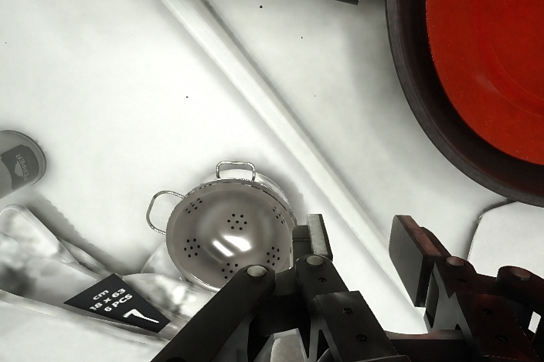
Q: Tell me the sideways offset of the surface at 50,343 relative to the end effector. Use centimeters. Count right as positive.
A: -21.0
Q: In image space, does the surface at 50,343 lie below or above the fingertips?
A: below
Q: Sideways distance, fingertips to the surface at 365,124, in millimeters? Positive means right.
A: 35
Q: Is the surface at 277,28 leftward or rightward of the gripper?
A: left
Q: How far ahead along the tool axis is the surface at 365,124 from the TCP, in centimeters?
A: 14.4
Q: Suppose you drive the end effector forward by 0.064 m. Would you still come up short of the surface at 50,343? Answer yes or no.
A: yes
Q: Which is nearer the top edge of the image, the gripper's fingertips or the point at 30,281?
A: the gripper's fingertips
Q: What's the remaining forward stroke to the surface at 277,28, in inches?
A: 5.6
